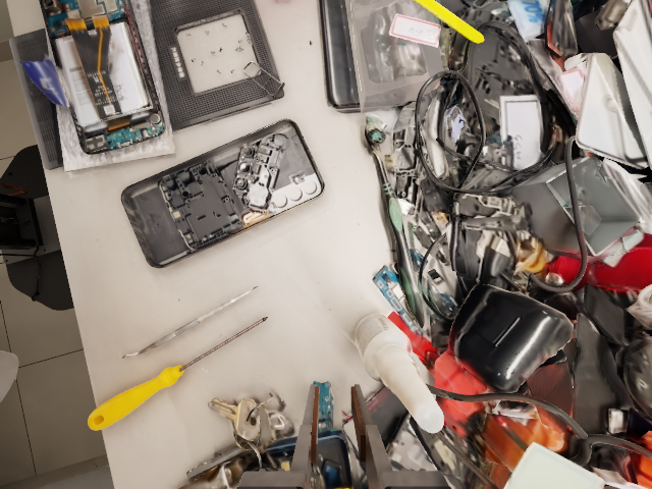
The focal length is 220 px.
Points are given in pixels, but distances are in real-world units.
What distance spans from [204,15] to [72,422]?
5.159 feet

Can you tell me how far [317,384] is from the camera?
0.19m

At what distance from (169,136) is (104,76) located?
67 mm

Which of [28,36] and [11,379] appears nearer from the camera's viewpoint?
[11,379]

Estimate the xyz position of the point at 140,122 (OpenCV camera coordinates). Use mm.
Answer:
(-168, -110, 197)

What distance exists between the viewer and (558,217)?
17.8cm

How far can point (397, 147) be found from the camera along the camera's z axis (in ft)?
0.66

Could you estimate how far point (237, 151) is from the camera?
0.20 metres

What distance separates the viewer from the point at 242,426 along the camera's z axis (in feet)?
0.59

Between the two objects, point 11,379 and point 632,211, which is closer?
point 11,379

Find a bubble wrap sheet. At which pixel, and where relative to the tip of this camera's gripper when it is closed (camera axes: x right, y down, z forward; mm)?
[73, 152], offset (-235, -200, 29)

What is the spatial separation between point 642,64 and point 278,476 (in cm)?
36.1

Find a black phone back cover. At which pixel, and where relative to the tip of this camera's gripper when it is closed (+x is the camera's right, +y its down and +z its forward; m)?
[296, 172], offset (-0.034, -0.183, 0.035)

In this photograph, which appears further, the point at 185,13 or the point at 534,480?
the point at 185,13

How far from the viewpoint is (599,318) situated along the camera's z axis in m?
0.17

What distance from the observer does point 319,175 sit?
196 mm

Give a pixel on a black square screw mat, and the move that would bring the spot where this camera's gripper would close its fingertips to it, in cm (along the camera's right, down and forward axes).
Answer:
(247, 91), offset (-8.1, -26.1, 3.7)

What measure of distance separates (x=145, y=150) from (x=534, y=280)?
0.37m

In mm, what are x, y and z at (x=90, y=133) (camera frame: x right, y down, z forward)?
(-211, -99, 196)

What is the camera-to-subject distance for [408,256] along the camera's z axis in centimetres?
19.0
